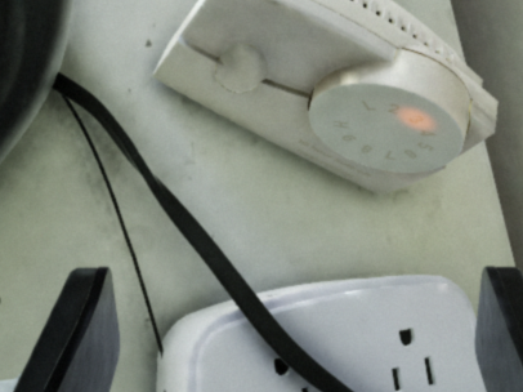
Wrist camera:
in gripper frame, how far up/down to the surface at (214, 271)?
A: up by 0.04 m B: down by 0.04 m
B
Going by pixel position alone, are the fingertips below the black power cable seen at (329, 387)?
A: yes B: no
B
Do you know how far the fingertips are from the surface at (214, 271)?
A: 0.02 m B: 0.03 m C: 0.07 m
C
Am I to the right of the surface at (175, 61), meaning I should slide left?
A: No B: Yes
B
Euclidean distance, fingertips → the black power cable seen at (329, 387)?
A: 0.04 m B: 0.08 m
B
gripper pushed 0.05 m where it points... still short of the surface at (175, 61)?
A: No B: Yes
B
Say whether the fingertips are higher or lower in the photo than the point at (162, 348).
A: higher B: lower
A
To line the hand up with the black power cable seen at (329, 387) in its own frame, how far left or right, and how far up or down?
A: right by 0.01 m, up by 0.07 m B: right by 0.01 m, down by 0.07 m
B
